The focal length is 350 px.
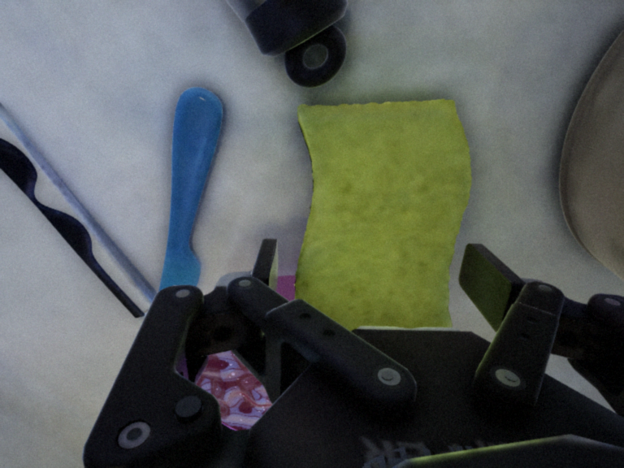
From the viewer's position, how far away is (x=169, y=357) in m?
0.083

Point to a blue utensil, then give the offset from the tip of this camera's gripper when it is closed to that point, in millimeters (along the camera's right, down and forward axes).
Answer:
(201, 110), offset (-79, -65, -8)

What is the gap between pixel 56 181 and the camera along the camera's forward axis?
0.189m

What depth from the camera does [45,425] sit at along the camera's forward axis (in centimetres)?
28.8

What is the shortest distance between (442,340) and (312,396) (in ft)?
0.134

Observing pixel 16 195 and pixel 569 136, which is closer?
pixel 569 136

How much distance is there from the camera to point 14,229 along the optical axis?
0.210 m

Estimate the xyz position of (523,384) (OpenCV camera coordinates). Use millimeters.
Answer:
(44, 31, 73)

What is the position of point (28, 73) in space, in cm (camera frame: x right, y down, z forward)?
(-13.3, -7.6, 16.5)

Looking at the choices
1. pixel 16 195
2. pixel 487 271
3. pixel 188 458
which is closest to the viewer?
pixel 188 458

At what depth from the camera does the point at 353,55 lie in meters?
0.161

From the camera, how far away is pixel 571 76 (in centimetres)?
16.6

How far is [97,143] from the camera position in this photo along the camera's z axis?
183 millimetres

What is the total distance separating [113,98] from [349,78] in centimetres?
11.5

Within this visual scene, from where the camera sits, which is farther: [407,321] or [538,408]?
[407,321]

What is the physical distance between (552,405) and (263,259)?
0.316ft

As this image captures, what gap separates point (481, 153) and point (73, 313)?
28.0 centimetres

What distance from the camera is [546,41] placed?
0.158m
